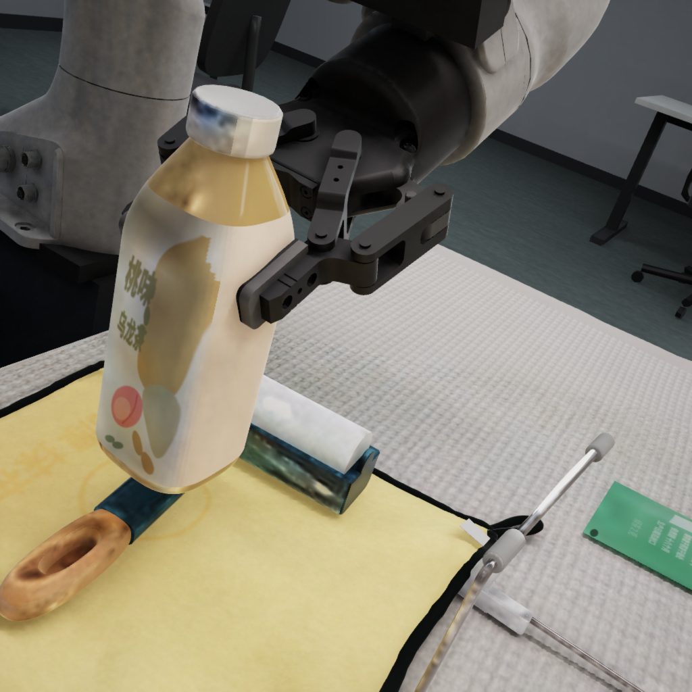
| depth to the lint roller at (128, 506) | 416 millimeters |
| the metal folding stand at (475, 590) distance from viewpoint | 285 millimeters |
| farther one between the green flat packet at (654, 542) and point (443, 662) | The green flat packet at (654, 542) |
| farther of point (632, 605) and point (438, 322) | Point (438, 322) |
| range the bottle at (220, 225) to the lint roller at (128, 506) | 181 millimeters |
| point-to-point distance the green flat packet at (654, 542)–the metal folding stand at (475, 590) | 327 millimeters |
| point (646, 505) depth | 604 millimeters |
